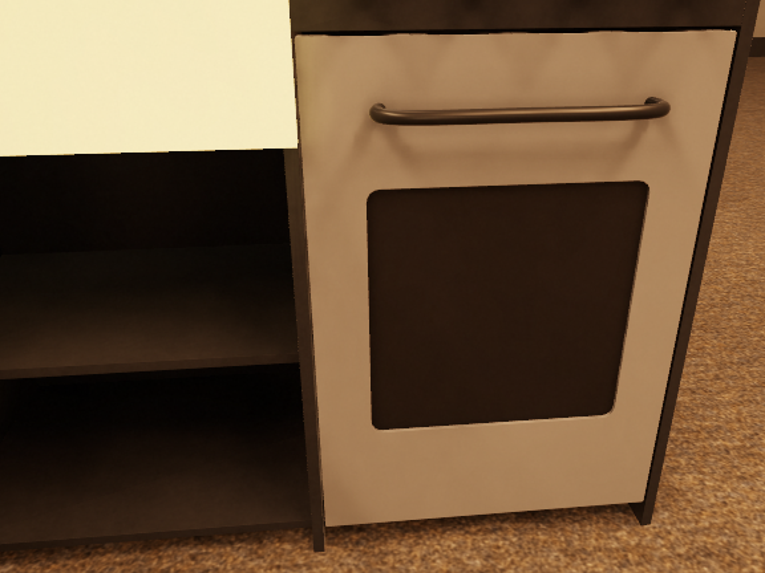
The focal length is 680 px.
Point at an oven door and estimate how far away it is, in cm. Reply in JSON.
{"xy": [511, 288], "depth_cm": 52.2}
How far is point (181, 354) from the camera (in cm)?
54.4
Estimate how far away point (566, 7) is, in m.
0.435
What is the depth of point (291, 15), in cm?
42.0
